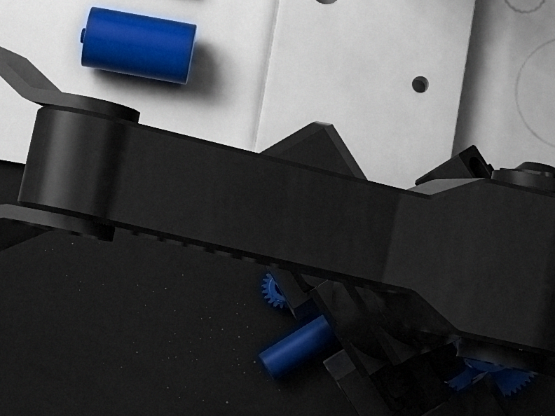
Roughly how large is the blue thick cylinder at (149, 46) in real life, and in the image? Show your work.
Actual span ≈ 6.3 cm
Edge pixels: (80, 35), (192, 54)
Apparent span = √((192 - 80)² + (54 - 35)²) = 114 px
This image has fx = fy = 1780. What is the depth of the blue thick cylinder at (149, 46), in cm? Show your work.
Depth = focal length · actual span / apparent span = 1780 · 6.3 / 114 = 98.4 cm
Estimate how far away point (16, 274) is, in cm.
98.3
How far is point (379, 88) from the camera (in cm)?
96.8
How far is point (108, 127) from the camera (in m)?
0.642
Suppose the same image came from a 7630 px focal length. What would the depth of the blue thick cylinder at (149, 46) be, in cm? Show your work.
Depth = focal length · actual span / apparent span = 7630 · 6.3 / 114 = 421.7 cm
